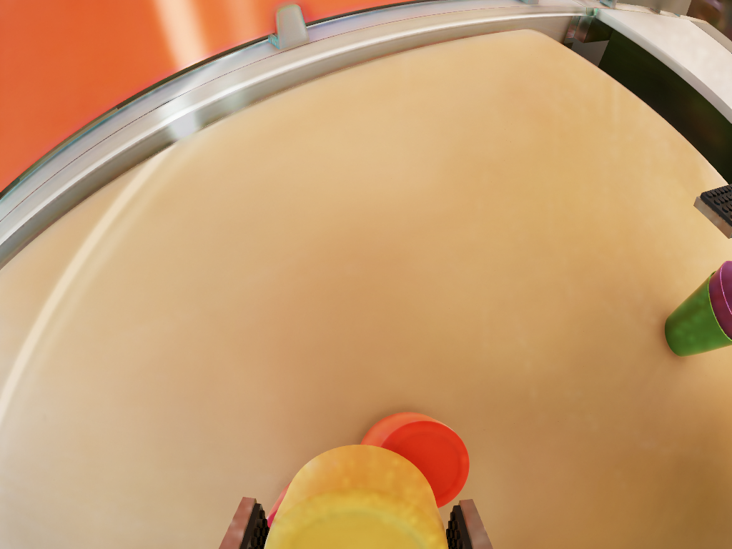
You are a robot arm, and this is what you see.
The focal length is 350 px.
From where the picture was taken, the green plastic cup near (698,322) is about 222 millimetres away.
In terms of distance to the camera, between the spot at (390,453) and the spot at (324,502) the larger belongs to the spot at (390,453).
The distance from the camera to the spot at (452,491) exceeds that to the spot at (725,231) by 80 millimetres.
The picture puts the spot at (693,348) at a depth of 238 millimetres.
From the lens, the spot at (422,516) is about 78 millimetres away.
